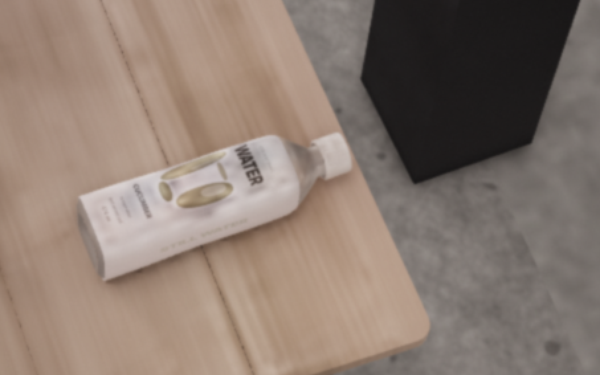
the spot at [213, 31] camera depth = 170 cm.
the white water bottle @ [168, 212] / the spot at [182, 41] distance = 20 cm.
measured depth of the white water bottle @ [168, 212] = 156 cm.
